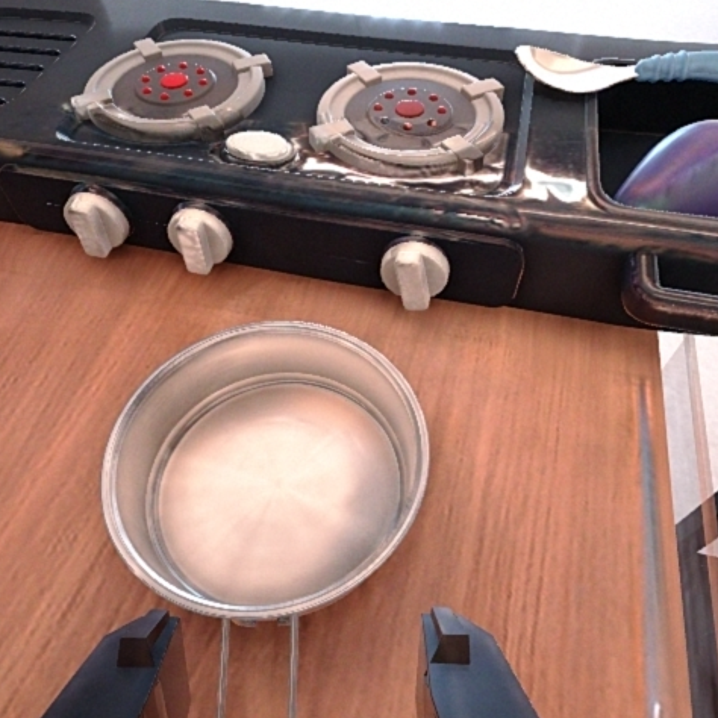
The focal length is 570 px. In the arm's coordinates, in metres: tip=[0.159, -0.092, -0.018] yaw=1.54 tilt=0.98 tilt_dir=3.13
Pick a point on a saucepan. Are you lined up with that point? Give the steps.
Saucepan: pixel (250, 518)
Spot straight below the gripper: (324, 700)
Error right in the image: about -0.027 m
Error up in the image: about 0.051 m
Image right, in the arm's axes = (cos(yaw), sin(yaw)) = (cos(1.54), sin(1.54)) = (0.031, 1.000)
Image up, in the arm's axes = (-sin(yaw), cos(yaw)) = (-1.000, 0.031)
Move = error right * image right + error up * image up = -0.027 * (0.031, 1.000) + 0.051 * (-1.000, 0.031) = (-0.052, -0.025) m
New position = tip + move = (0.159, -0.092) + (-0.052, -0.025) = (0.107, -0.117) m
Length of the move = sqrt((-0.052)^2 + (-0.025)^2) = 0.058 m
Lined up (within 0.02 m)? 0.058 >= 0.02, so no
